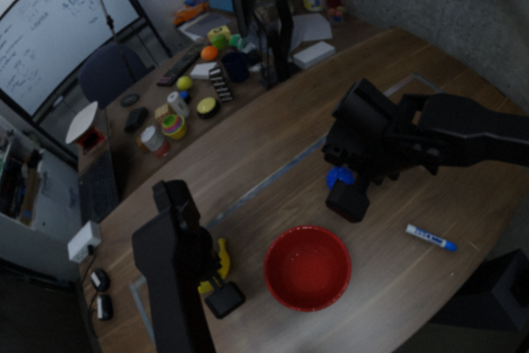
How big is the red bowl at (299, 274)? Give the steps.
Real size: about 16.3 cm
Edges: (263, 268), (351, 268)
Size in the image = 351 - 263 = 88 px
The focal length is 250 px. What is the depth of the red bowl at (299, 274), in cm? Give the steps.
Distance = focal length * real size / size in the image = 250 * 16.3 / 88 = 46.3 cm
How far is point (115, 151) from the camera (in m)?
0.88
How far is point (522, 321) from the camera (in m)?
0.34
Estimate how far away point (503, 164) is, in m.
0.49
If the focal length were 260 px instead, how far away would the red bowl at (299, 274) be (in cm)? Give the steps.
Distance = focal length * real size / size in the image = 260 * 16.3 / 88 = 48.2 cm
